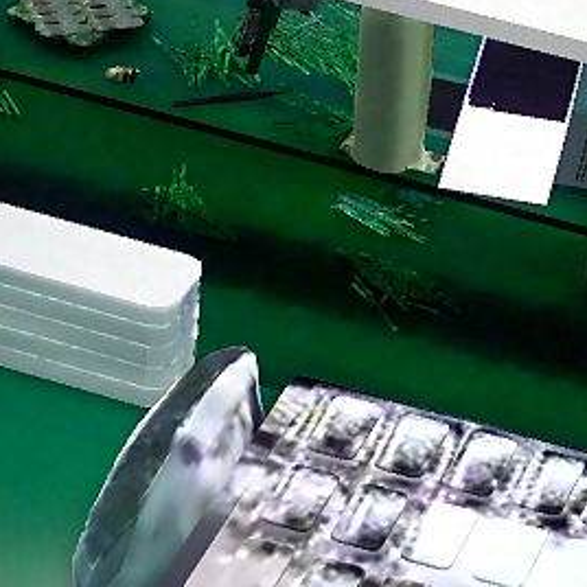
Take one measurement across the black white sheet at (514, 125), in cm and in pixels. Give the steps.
Physical size ≈ 11.1 cm
Edges: (460, 111), (564, 138)
Apparent size = √((564 − 460)² + (138 − 111)²) = 107 px
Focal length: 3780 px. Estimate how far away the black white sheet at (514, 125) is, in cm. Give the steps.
Depth = focal length × physical size / apparent size = 3780 × 11.1 / 107 = 392.1 cm
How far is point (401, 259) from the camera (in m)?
3.626
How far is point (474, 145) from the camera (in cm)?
379.1
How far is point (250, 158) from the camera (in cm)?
375.3
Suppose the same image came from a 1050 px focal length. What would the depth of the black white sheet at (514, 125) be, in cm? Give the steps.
Depth = focal length × physical size / apparent size = 1050 × 11.1 / 107 = 108.9 cm
